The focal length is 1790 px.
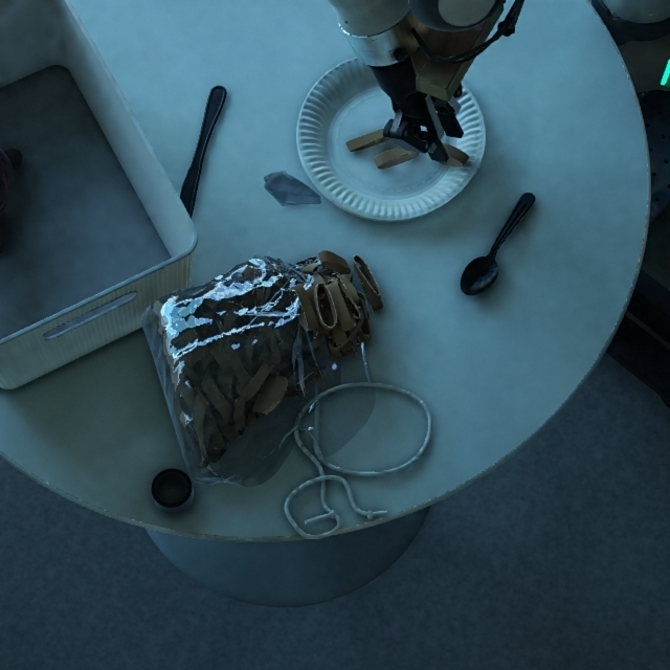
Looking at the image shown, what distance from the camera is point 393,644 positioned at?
2990mm

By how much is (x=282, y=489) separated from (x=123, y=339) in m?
0.253

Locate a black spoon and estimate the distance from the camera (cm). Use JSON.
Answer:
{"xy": [472, 278], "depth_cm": 204.8}

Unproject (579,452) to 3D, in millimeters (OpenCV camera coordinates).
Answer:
(425, 205, 3123)

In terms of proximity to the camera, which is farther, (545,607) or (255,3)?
(545,607)

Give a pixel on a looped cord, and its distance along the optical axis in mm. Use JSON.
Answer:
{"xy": [330, 512], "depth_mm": 1941}

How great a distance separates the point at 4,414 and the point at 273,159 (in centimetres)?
43.3

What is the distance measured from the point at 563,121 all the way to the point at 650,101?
0.910 ft

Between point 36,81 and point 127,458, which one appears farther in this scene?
point 36,81

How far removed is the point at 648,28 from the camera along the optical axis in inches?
87.03

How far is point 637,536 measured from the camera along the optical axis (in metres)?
3.065

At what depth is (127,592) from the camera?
302.1 centimetres

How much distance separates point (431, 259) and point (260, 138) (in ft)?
0.831

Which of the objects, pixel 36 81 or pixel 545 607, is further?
pixel 545 607

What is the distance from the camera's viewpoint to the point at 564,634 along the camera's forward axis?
9.838ft

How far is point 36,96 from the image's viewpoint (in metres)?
2.135

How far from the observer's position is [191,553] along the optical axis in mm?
3042

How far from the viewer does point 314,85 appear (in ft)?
6.958

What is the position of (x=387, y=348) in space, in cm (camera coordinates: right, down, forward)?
(6.0, 1.5, 201.9)

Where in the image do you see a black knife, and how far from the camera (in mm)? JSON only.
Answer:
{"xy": [214, 102], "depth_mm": 2134}
